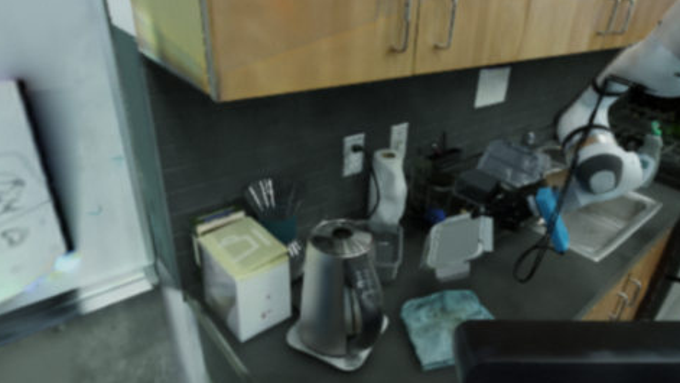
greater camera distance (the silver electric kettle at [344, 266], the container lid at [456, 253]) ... The container lid
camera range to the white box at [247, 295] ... 84.8 centimeters
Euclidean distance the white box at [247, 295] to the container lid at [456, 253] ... 41.2 centimeters
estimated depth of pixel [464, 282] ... 103.9 centimeters
